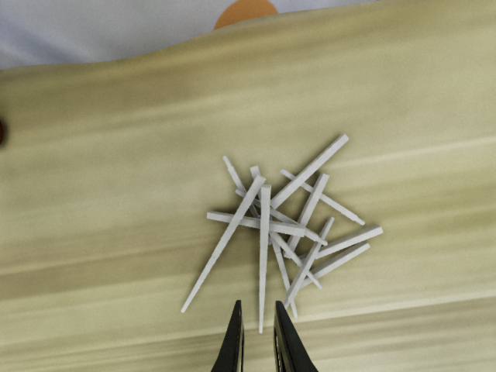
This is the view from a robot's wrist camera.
Relative to the end effector, pixel (472, 359) falls on the right.
The side-to-side move that centers the gripper on pixel (470, 203) is 20.4 centimeters right.
The along-axis distance from the fingertips to pixel (472, 359) works out to 3.0 centimeters.
The fingertips would draw even with pixel (458, 247) after a forward move of 5.3 centimeters.
